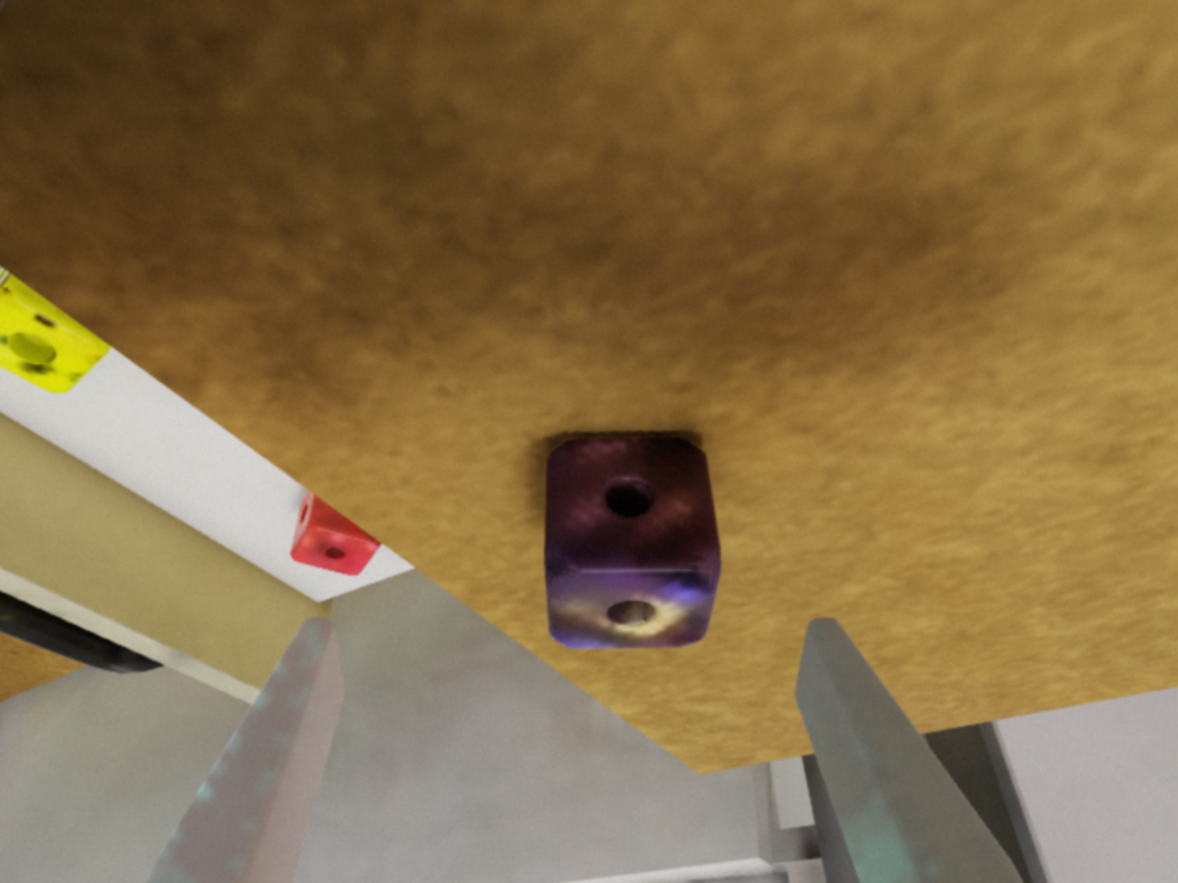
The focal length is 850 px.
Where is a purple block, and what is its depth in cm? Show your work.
Position in the image: (614, 499)
Opposite edges: (633, 437), (633, 648)
Size in the image = 648 − 437 = 211 px
Actual size ≈ 4.7 cm
Distance = focal length × actual size / size in the image = 850 × 4.7 / 211 = 18.9 cm
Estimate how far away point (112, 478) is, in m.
0.393
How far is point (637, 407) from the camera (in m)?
0.184
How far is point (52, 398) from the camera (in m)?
0.351
